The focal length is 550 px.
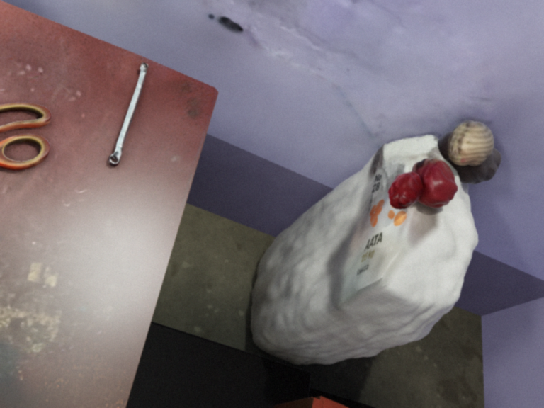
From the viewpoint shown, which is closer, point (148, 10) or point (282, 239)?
point (148, 10)

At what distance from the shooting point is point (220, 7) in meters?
1.283

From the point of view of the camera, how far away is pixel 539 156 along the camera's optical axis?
156.6 centimetres

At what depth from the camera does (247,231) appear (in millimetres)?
2170

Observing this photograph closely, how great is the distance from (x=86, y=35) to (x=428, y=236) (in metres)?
0.884

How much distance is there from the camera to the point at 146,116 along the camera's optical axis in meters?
0.903

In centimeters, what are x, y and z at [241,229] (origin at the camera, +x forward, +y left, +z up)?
(216.3, 11.8, -9.9)

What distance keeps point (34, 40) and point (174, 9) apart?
0.512m

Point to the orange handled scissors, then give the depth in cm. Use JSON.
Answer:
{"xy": [44, 149], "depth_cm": 78.1}

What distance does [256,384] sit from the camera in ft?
5.917

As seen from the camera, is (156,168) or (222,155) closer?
(156,168)

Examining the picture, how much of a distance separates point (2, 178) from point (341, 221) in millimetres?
1037

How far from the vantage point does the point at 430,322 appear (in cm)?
143.7

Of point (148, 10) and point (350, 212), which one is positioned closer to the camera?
point (148, 10)

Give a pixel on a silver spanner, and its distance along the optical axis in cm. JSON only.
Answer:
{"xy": [117, 149], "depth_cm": 83.6}

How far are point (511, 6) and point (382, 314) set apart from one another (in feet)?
2.516

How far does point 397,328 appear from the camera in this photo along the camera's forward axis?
1.440m

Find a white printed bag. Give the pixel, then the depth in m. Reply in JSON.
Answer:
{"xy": [378, 285], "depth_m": 1.264}

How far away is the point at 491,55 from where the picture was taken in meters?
1.287

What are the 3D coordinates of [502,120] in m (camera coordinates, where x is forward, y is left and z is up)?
(1.466, -0.613, 0.221)
